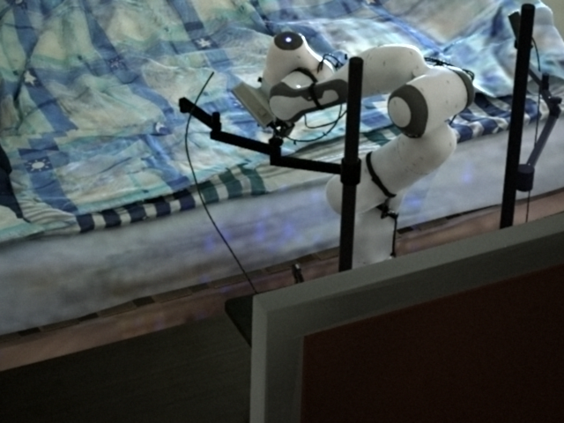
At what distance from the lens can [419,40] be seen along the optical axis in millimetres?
5724

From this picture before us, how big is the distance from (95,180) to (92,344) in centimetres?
40.0

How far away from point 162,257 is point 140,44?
0.93 metres

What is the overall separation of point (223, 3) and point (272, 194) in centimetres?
92.6

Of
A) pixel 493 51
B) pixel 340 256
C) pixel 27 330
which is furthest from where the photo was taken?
pixel 27 330

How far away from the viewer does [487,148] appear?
5.33 metres

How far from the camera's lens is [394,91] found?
4498 mm

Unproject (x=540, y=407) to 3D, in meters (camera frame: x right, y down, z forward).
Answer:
(0.404, 0.306, 3.217)

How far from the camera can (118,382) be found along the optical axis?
6226 millimetres

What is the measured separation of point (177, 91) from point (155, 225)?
0.63 metres

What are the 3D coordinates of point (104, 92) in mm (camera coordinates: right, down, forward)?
(-470, -316, 5457)

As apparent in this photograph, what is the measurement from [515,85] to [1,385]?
7.492 ft

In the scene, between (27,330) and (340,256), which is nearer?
(340,256)

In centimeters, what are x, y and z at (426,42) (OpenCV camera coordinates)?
(40.2, -46.9, 571.7)

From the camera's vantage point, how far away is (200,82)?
5.51 meters

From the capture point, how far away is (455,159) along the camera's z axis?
5.29 meters

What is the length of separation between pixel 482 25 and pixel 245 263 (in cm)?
112.0

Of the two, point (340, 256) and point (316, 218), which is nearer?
point (340, 256)

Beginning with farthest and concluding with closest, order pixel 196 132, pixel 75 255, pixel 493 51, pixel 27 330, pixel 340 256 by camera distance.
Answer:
pixel 27 330 > pixel 493 51 > pixel 196 132 > pixel 75 255 > pixel 340 256

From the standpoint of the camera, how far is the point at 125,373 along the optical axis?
6.26 m

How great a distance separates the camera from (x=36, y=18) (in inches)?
224.24

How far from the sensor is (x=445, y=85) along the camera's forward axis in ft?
14.82

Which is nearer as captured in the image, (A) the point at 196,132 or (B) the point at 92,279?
(B) the point at 92,279
